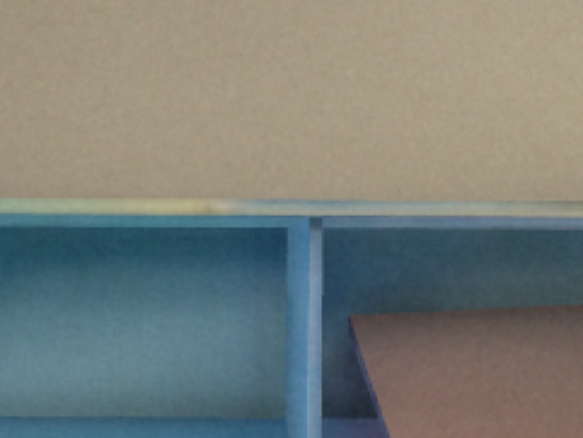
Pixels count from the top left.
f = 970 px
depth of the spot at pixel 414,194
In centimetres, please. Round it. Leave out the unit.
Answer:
22
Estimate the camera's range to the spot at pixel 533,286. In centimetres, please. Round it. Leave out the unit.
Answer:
21
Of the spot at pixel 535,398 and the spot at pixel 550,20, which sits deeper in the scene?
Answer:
spot at pixel 550,20
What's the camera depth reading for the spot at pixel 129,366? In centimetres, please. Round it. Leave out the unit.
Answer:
21
